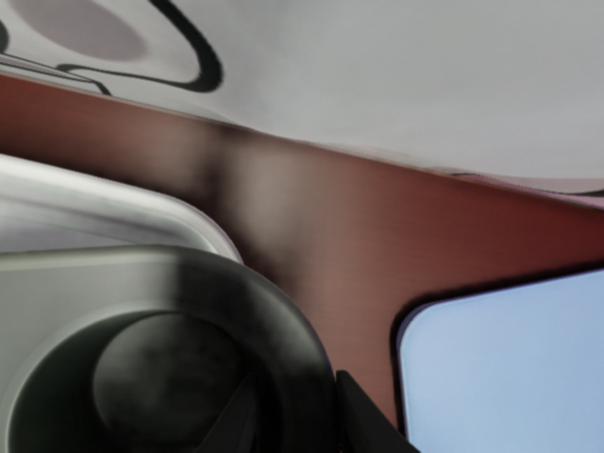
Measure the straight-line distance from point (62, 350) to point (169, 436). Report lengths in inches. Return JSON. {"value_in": 2.0}
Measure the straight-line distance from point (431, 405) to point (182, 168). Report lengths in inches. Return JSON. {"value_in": 9.8}
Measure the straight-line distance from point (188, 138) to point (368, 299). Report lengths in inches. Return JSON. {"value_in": 6.5}
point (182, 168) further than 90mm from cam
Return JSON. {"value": true}
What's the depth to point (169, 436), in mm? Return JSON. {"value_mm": 110}
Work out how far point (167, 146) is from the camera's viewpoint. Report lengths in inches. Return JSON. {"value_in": 8.2}
